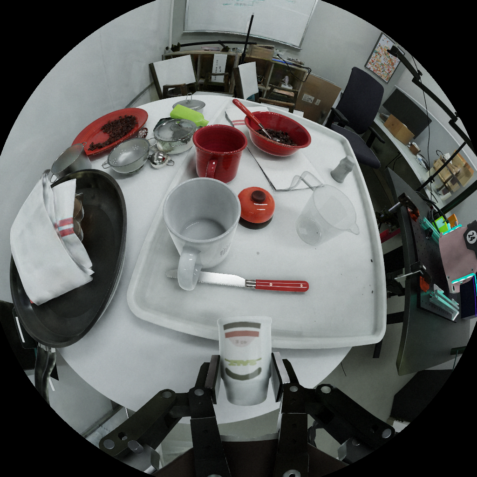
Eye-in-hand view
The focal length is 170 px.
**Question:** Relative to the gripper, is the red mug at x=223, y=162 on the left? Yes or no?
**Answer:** Yes.

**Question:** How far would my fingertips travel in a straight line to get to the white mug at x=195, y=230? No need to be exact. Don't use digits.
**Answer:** Nineteen centimetres.

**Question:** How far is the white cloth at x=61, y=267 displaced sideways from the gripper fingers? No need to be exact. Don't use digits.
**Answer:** Left: twenty-seven centimetres.

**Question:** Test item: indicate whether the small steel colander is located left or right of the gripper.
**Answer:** Left.

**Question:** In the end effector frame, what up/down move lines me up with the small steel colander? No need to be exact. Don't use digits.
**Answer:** Up: twenty-six centimetres.

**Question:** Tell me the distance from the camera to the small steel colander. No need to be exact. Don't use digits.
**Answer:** Thirty centimetres.

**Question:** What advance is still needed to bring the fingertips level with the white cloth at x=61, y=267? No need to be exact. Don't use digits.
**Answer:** Four centimetres.

